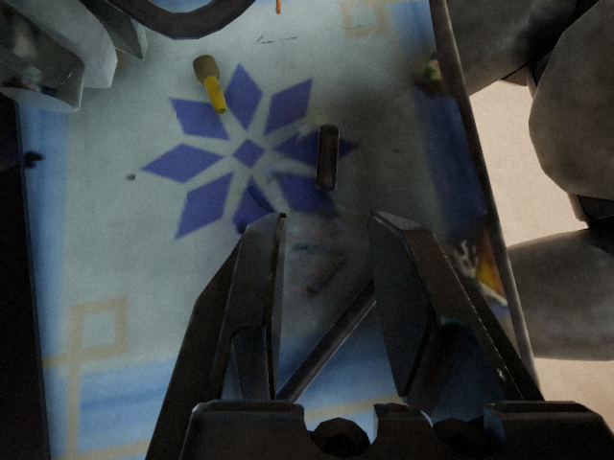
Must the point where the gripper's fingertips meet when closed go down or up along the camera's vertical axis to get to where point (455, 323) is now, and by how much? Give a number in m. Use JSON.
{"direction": "down", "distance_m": 0.019}

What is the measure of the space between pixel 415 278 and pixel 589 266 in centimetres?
23.8

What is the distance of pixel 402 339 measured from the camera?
72 mm

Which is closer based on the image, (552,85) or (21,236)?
(21,236)

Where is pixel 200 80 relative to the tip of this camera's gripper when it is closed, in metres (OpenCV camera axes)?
(-0.053, -0.061, 0.039)

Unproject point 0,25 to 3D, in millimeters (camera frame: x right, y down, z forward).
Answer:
(-80, -53, 90)

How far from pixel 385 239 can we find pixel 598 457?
63 millimetres

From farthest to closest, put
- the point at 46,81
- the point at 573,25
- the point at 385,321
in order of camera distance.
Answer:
1. the point at 573,25
2. the point at 46,81
3. the point at 385,321

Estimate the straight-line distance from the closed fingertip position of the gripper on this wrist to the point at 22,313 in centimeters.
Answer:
11.4

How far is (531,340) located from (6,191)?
33.6 centimetres

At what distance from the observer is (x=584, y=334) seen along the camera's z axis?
0.238 metres

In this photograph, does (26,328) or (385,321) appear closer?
(385,321)

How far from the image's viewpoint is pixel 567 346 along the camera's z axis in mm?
250

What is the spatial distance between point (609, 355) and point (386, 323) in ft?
0.797

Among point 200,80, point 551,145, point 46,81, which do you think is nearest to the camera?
point 46,81

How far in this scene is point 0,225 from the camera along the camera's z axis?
13.0 cm

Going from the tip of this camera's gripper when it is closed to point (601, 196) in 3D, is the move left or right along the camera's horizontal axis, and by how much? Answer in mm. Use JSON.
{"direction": "right", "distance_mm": 187}

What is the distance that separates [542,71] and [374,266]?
0.258m

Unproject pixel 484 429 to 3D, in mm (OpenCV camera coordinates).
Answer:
(16, 18, 31)

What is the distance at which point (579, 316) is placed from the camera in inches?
9.40

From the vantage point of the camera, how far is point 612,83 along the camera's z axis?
0.199 metres

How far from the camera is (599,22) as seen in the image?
20.3 cm

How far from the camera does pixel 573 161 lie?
0.768ft

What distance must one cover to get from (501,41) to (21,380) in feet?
1.130

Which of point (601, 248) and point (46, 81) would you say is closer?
point (46, 81)

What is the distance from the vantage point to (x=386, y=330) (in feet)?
0.278

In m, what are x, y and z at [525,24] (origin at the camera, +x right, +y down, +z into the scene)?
(0.158, -0.149, 0.251)
